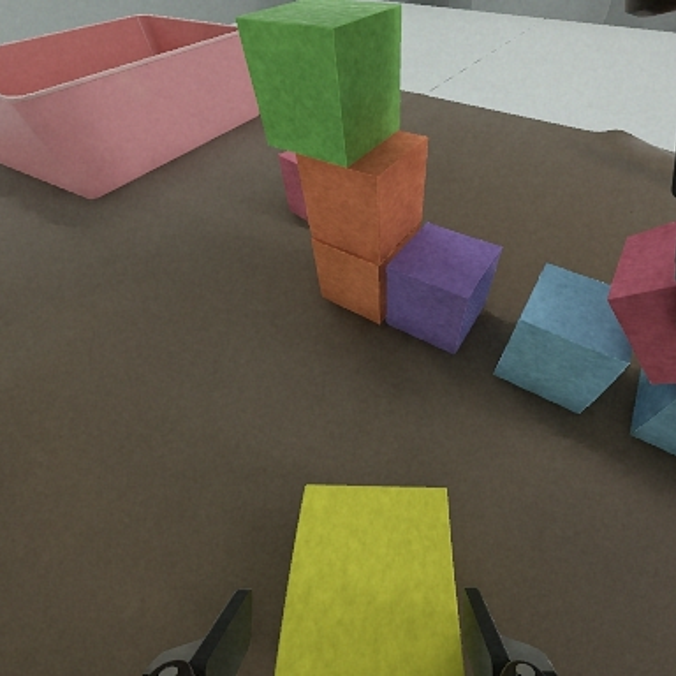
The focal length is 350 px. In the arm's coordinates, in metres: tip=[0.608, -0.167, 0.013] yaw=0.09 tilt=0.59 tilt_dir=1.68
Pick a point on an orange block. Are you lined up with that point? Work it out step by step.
Orange block: at (374, 192)
Where the gripper would land: (363, 596)
Offset right in the picture ~ 0.007 m
Offset up in the picture ~ 0.186 m
Picture right, in the arm's axes = (cos(yaw), sin(yaw)) = (cos(0.09), sin(0.09)) = (0.996, 0.090)
Picture up, in the arm's axes = (-sin(yaw), cos(yaw)) = (-0.090, 0.996)
Move = offset right * picture right + offset up * picture up = 0.007 * (0.996, 0.090) + 0.186 * (-0.090, 0.996) = (-0.010, 0.186) m
New position = tip + move = (0.608, -0.167) + (-0.010, 0.186) = (0.598, 0.019) m
Length of the move = sqrt((-0.010)**2 + 0.186**2) = 0.186 m
Lined up (within 0.02 m)? 0.186 >= 0.02, so no
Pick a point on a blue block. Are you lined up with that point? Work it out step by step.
Blue block: at (544, 349)
Where the gripper would land: (363, 596)
Offset right in the picture ~ 0.110 m
Offset up in the picture ~ 0.120 m
Picture right, in the arm's axes = (cos(yaw), sin(yaw)) = (cos(0.09), sin(0.09)) = (0.996, 0.090)
Picture up, in the arm's axes = (-sin(yaw), cos(yaw)) = (-0.090, 0.996)
Move = offset right * picture right + offset up * picture up = 0.110 * (0.996, 0.090) + 0.120 * (-0.090, 0.996) = (0.099, 0.129) m
New position = tip + move = (0.608, -0.167) + (0.099, 0.129) = (0.707, -0.038) m
Length of the move = sqrt(0.099**2 + 0.129**2) = 0.163 m
Lined up (within 0.02 m)? 0.163 >= 0.02, so no
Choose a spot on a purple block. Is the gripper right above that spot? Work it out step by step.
Purple block: at (419, 277)
Where the gripper would land: (363, 596)
Offset right in the picture ~ 0.036 m
Offset up in the picture ~ 0.170 m
Picture right, in the arm's axes = (cos(yaw), sin(yaw)) = (cos(0.09), sin(0.09)) = (0.996, 0.090)
Picture up, in the arm's axes = (-sin(yaw), cos(yaw)) = (-0.090, 0.996)
Move = offset right * picture right + offset up * picture up = 0.036 * (0.996, 0.090) + 0.170 * (-0.090, 0.996) = (0.021, 0.173) m
New position = tip + move = (0.608, -0.167) + (0.021, 0.173) = (0.629, 0.006) m
Length of the move = sqrt(0.021**2 + 0.173**2) = 0.174 m
Lined up (within 0.02 m)? 0.174 >= 0.02, so no
